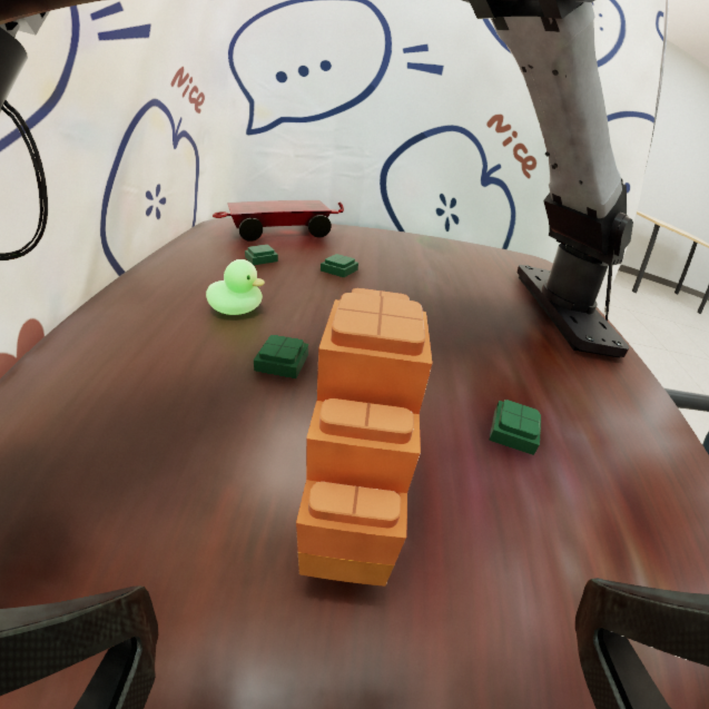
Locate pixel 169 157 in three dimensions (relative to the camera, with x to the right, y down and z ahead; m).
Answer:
(-0.255, -0.278, 0.444)

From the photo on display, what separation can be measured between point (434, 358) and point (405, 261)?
0.222 m

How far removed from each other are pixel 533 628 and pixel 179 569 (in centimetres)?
16.0

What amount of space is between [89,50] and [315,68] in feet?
1.223

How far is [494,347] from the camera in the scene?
0.320 m

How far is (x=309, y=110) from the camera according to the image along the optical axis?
1.784 ft

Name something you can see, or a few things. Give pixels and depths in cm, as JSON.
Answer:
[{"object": "red toy vehicle", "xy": [240, 214], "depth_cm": 48.1}, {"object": "green toy duck", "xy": [235, 281], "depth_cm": 30.1}]

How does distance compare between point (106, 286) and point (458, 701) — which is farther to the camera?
point (106, 286)

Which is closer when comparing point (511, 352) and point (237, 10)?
point (511, 352)

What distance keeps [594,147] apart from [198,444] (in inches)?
14.05

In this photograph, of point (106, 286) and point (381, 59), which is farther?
point (381, 59)

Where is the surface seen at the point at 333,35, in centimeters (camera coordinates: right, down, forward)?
(-3.2, -52.7, 47.9)

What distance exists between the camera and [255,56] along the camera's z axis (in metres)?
0.498

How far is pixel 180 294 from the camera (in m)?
0.355

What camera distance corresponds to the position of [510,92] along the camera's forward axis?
1.700ft

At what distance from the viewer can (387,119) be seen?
0.547 meters

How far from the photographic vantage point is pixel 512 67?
0.493 metres

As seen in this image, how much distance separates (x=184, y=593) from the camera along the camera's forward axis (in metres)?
0.129
